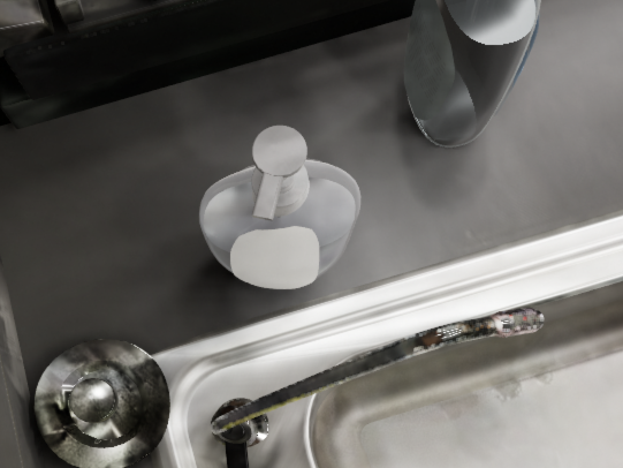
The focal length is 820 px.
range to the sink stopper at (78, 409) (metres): 0.47
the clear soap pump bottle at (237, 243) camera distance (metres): 0.45
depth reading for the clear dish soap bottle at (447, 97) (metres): 0.51
